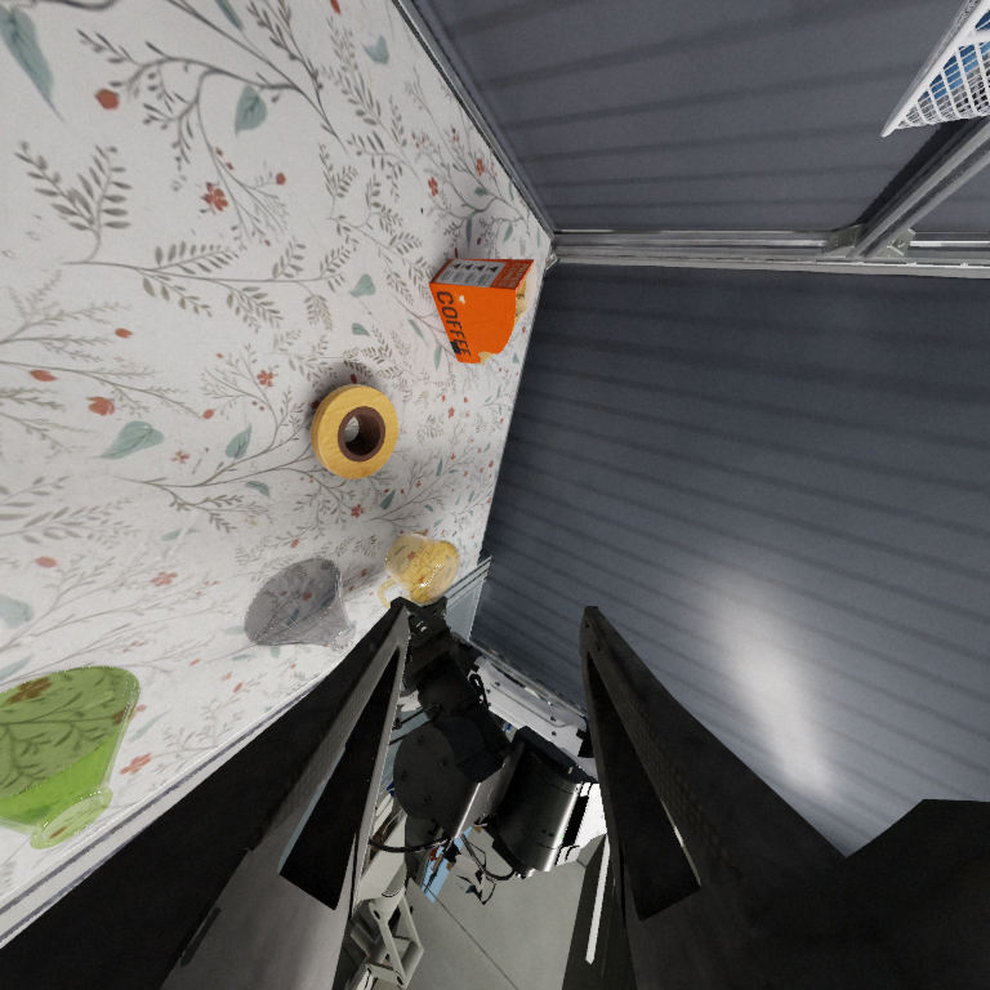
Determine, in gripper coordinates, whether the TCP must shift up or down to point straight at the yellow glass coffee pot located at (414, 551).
down
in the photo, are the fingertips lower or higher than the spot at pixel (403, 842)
Higher
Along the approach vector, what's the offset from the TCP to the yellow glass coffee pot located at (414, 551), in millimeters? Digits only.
285
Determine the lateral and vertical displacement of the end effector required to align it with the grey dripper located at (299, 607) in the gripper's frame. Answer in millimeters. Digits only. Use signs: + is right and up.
-208, -187
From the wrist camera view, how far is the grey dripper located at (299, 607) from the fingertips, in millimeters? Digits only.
318
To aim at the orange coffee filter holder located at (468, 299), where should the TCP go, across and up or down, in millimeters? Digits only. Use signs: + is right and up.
-37, +91
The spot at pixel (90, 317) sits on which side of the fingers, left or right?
left
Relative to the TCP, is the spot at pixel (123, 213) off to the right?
Nope
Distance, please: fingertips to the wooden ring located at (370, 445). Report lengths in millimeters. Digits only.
309
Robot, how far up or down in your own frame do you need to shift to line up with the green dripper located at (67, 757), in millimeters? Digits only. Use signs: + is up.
-157
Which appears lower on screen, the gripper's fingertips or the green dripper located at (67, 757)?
The green dripper located at (67, 757)
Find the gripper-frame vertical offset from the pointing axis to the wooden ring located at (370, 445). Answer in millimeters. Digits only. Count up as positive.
-51
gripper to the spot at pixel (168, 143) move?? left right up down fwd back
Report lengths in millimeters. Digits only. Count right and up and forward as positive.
-194, +166, +195
